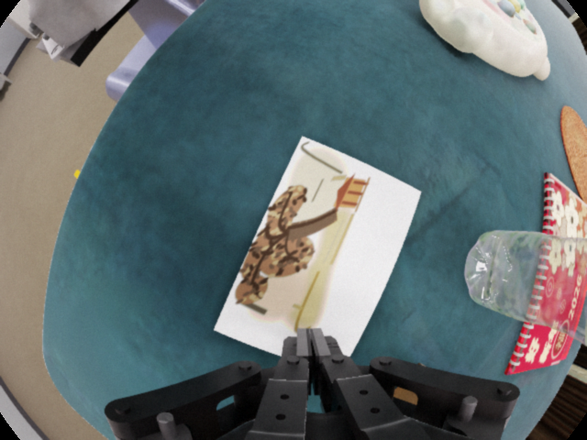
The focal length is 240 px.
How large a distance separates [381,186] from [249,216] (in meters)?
0.090

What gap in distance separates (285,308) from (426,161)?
0.472ft

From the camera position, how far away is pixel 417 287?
0.153 metres

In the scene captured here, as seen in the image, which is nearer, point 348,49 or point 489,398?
point 489,398

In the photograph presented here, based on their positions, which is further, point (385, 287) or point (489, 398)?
point (385, 287)

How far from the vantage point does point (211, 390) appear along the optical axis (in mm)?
61

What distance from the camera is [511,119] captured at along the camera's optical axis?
0.160 metres

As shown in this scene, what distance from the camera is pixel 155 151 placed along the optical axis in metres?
0.159

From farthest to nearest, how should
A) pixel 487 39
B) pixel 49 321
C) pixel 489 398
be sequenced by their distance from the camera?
pixel 49 321
pixel 487 39
pixel 489 398

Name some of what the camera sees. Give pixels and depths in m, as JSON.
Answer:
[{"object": "white picture card", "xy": [343, 212], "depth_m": 0.154}]

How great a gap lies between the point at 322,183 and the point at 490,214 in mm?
147

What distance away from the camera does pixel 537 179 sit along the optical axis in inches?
6.17

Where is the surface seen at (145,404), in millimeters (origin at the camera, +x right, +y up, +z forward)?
(-42, -53, 46)

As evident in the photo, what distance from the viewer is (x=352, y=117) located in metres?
0.160

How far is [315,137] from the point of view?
0.521 ft

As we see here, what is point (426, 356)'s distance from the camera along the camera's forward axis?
15.0 cm

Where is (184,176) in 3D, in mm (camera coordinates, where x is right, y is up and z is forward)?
(-77, 31, 158)

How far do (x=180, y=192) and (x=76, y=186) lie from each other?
0.398ft
